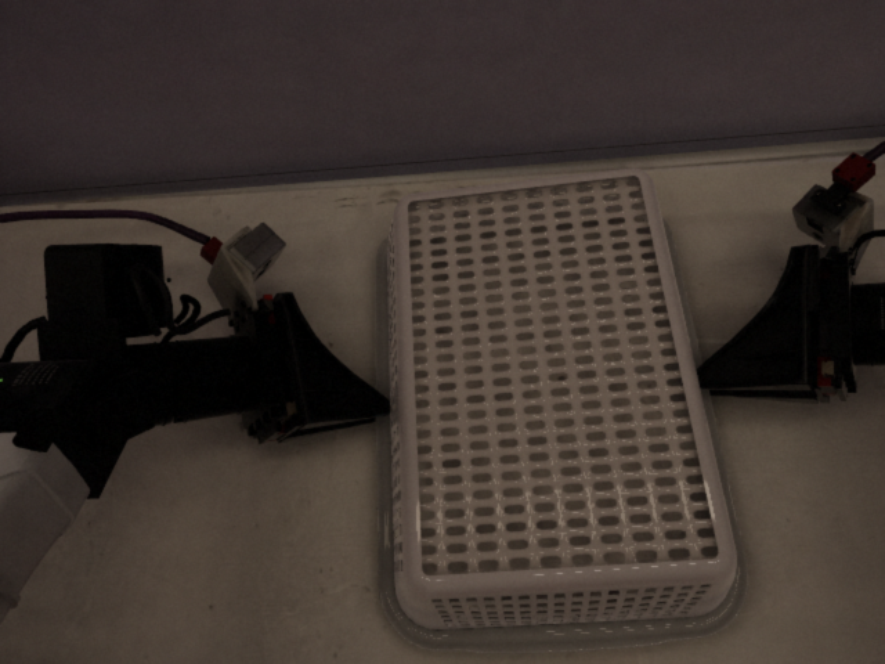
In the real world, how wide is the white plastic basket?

0.256 meters

